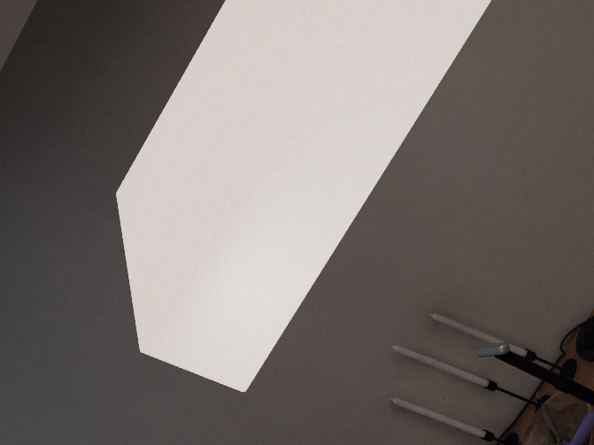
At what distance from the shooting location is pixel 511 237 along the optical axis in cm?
436.1

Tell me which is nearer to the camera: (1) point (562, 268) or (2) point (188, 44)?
(2) point (188, 44)

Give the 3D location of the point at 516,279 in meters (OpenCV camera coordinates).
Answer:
(0.625, 0.161, 4.427)

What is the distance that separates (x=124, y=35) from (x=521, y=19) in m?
1.031

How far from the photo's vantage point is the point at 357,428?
4.570m

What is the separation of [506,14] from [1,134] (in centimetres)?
133.4

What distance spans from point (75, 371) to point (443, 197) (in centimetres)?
111.9

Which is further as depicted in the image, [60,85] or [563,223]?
[563,223]

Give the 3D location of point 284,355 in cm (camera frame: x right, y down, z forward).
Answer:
(-3.5, 37.5, 441.2)

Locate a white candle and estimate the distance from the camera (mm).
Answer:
(465, 374), 4433 mm

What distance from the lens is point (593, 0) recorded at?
4.073 meters

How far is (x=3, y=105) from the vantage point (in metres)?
3.937

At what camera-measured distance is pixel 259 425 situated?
4508 millimetres

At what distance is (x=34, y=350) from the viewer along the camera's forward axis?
427.1cm

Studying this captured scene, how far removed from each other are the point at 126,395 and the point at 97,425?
4.87 inches

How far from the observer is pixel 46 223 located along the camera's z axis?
410.4cm

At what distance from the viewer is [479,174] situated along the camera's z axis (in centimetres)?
425.3
